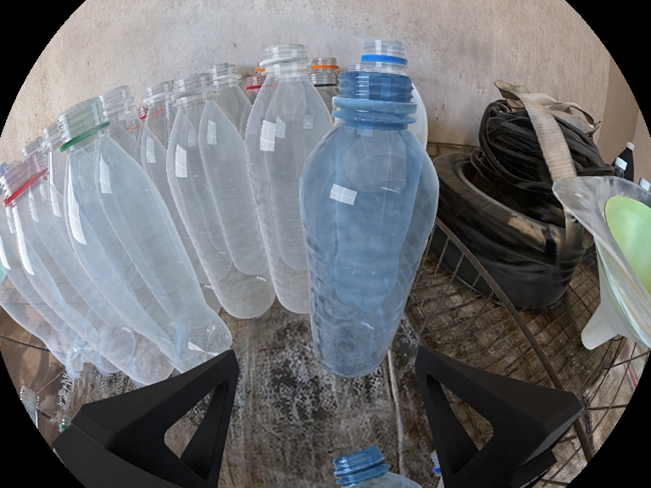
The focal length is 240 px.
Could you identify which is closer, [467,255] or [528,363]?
[467,255]

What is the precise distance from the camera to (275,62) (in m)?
0.102

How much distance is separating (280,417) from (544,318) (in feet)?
1.029

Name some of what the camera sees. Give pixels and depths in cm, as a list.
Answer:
- standing bottle (136,278): 8.6 cm
- blue plastic bottle (350,226): 7.8 cm

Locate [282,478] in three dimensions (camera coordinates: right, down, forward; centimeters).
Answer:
(-3.1, 16.8, 10.7)

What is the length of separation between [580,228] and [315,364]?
0.289 metres

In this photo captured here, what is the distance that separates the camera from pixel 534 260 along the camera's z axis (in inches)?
7.08

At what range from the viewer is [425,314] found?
0.727 ft

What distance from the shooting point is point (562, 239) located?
0.519 ft

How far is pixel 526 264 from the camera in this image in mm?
185

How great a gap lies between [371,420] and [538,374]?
0.182 metres

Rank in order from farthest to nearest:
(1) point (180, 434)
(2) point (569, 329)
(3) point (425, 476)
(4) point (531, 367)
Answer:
(2) point (569, 329)
(4) point (531, 367)
(1) point (180, 434)
(3) point (425, 476)

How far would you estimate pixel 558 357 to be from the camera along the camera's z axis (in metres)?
0.149

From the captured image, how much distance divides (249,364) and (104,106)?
229mm

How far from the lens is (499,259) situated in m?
0.205

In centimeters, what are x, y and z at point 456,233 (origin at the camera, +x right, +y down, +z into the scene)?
(15.2, -1.2, 24.4)

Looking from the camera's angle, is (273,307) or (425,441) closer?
(425,441)

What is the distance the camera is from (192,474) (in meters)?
0.043
